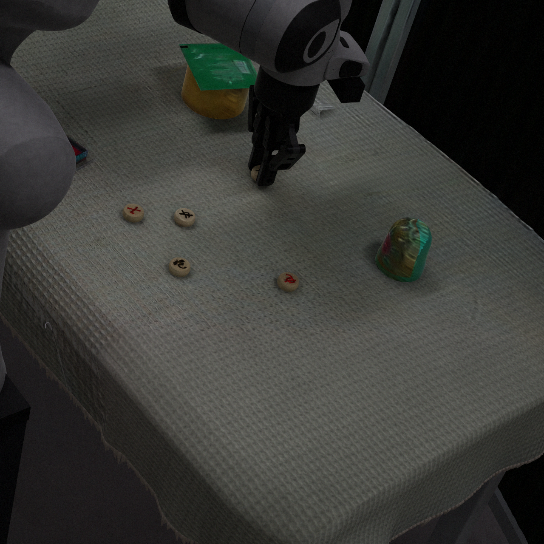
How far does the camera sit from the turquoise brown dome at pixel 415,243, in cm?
The depth is 156 centimeters.

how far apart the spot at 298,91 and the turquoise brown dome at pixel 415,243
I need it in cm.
It's about 23 centimeters.

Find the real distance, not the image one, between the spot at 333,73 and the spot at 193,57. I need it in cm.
Roughly 27 centimeters in a straight line.

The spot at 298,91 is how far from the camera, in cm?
153 centimeters from the camera.

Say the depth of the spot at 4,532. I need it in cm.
The spot at 4,532 sits about 146 centimeters away.

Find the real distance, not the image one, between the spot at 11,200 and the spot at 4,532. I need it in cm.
About 58 centimeters apart.

